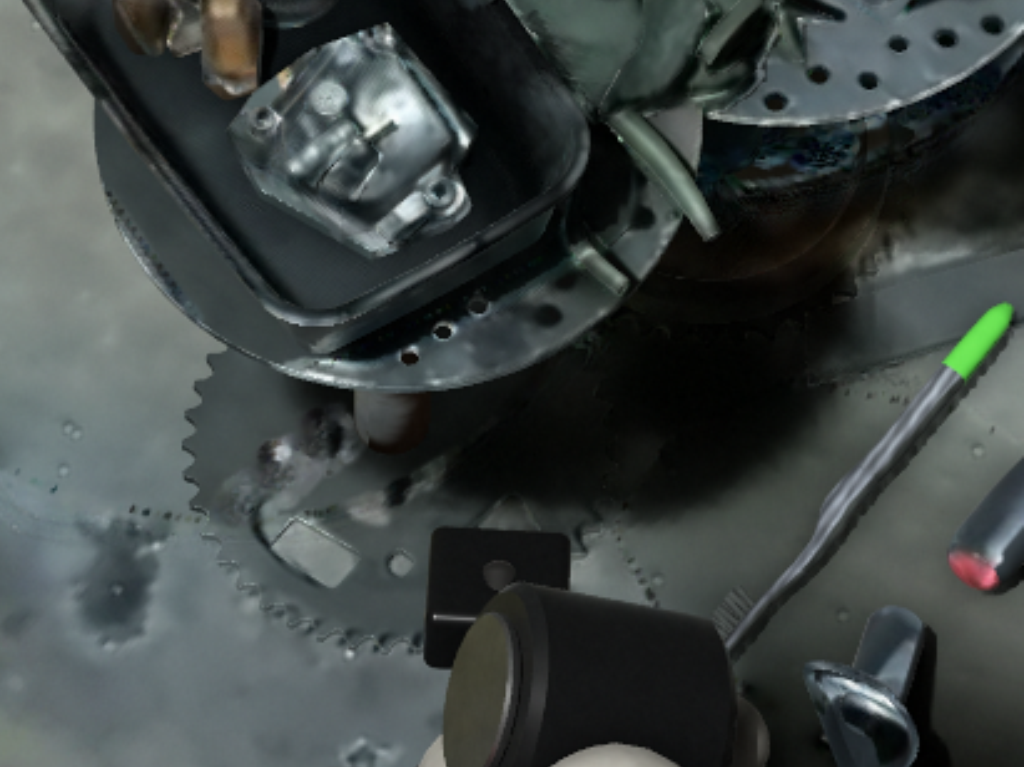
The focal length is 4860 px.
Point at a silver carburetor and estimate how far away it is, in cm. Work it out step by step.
Position in the image: (399, 188)
Edges: (287, 67), (433, 234)
Size in the image = √((433 - 287)² + (234 - 67)²) = 222 px
Physical size ≈ 7.4 cm
Distance from the camera = focal length · physical size / size in the image = 4860 · 7.4 / 222 = 162.0 cm
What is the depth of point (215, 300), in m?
1.533
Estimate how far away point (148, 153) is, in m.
1.502
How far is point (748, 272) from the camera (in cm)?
180.1
